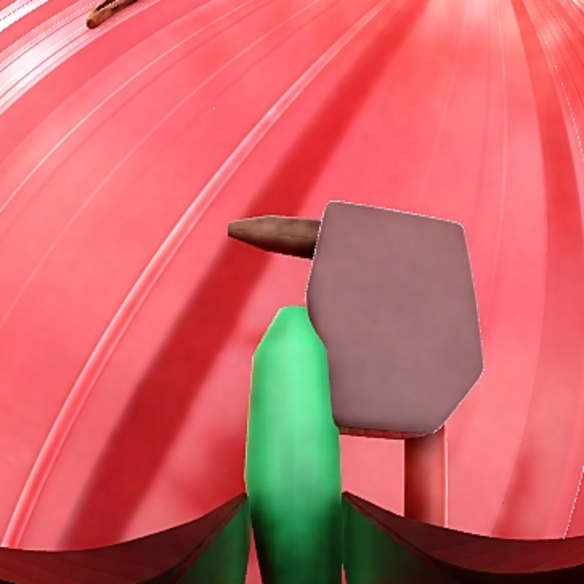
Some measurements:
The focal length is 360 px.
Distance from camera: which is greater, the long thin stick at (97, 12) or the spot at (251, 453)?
long thin stick at (97, 12)
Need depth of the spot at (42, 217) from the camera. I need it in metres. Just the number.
0.214
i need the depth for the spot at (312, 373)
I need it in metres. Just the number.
0.094
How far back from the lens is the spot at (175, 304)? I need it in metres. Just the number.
0.173
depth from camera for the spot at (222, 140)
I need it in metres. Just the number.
0.257
